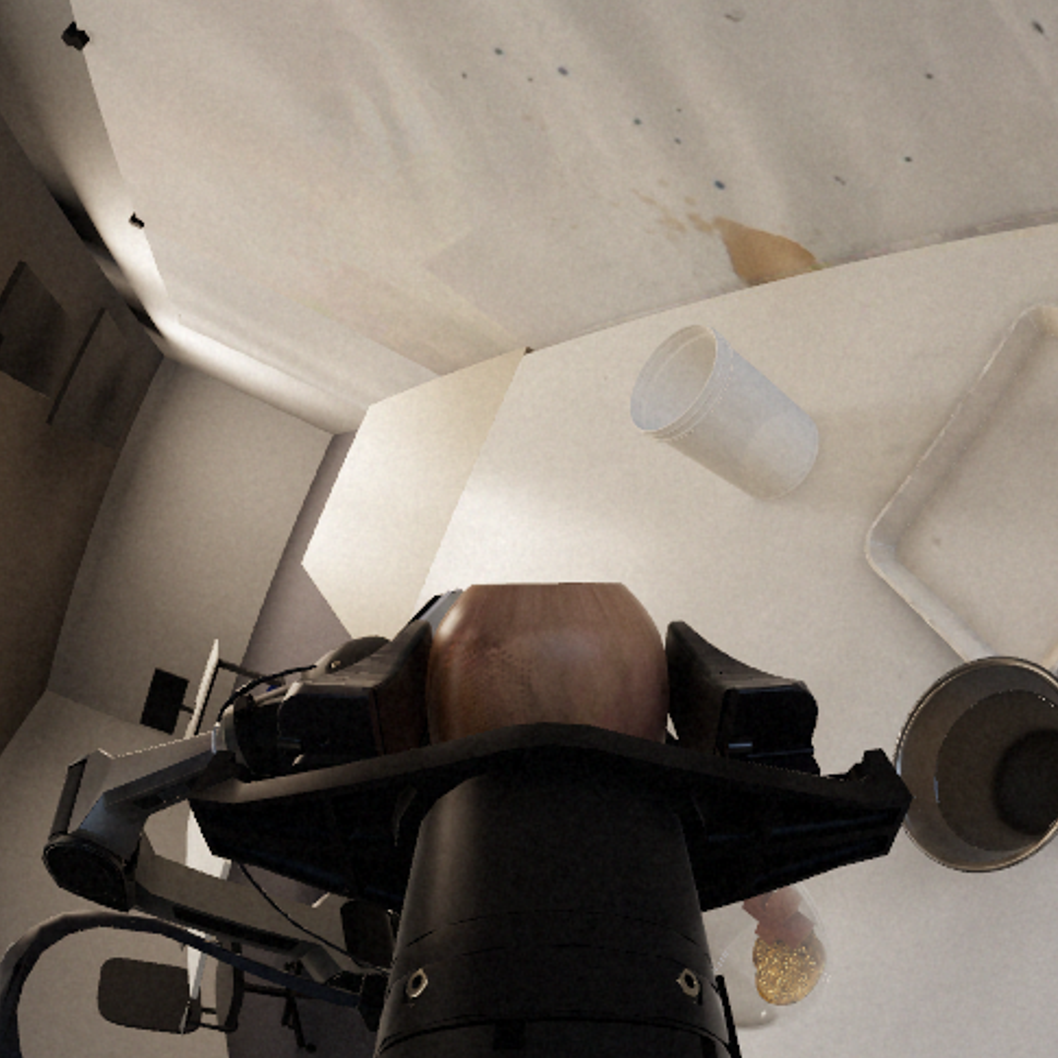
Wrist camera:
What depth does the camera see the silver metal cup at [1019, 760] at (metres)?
0.215 m.
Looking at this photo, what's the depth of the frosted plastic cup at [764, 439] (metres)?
0.472 m.
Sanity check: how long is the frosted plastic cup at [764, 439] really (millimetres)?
166 mm.
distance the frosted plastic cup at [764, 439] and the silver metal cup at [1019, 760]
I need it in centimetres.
31.2 cm.
